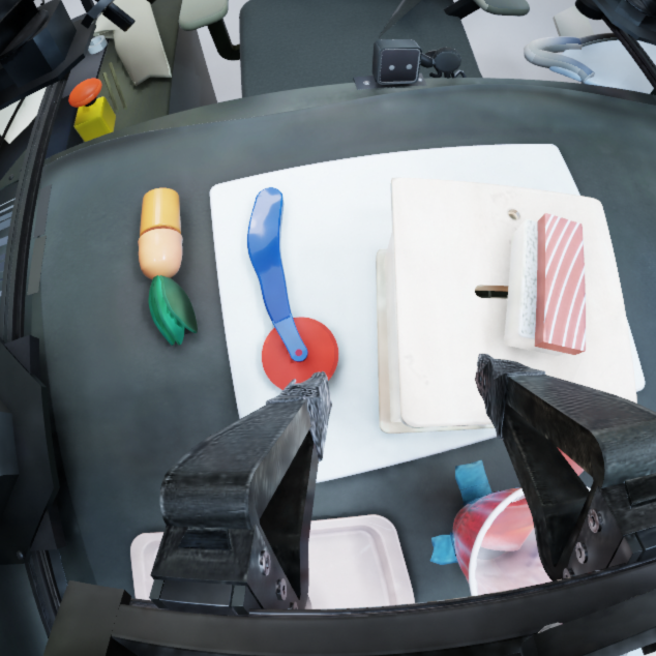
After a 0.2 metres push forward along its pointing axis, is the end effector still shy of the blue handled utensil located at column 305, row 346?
no
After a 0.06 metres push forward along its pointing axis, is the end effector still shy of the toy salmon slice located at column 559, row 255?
yes
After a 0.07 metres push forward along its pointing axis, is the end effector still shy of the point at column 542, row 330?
no
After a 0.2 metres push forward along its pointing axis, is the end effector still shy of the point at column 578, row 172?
yes
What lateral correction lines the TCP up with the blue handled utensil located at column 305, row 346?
That's 2.2 inches to the left.
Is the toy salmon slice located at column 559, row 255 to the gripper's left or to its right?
Looks like right.
